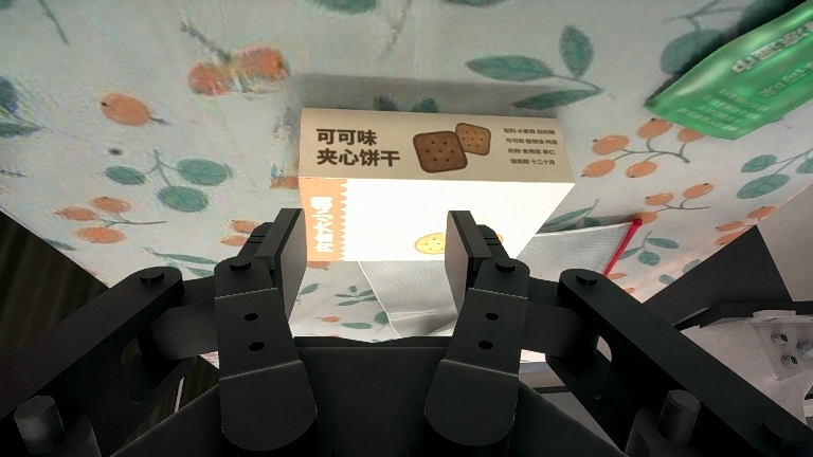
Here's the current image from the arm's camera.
* **the green flat packet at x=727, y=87 lateral offset from jaws (m; positive means right):** +0.19
* **alignment offset from the tool axis to the spot at x=192, y=73 (m; positive means right and down):** -0.09, -0.04
* **gripper-frame vertical shift to the green flat packet (m; positive means down):** -0.03
* **in-hand camera vertical offset from the gripper's centerline to the spot at x=590, y=40 (m; use signs: + is down):** -0.06
* **claw alignment to the spot at x=667, y=107 (m; use signs: + is right and down):** +0.16, -0.02
